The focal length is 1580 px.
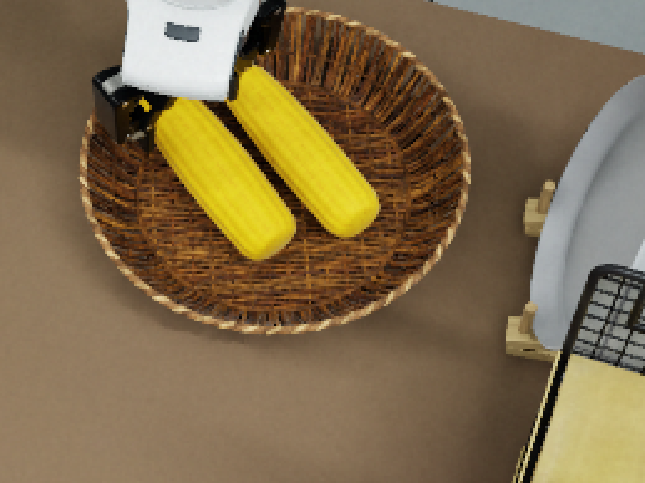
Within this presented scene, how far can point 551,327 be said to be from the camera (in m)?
1.076

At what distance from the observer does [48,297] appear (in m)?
1.116

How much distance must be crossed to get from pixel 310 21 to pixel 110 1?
0.171m

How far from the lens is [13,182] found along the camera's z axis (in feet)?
3.821

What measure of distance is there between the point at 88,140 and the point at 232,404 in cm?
21.8

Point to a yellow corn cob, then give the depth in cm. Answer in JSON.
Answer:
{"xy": [250, 210], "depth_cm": 109.4}

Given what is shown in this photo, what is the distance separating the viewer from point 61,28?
1239 millimetres

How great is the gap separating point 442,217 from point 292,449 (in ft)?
0.645

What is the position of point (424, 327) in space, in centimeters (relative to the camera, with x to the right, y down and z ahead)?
(7.1, 6.0, 111.5)

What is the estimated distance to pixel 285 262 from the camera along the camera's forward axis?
1.134 metres

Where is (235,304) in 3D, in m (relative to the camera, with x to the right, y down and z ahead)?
(-0.061, 0.045, 1.109)

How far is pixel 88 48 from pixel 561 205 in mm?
385

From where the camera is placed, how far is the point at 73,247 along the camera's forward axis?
1.138m

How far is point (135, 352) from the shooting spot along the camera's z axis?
1.097 metres

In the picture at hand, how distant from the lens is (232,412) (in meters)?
1.076
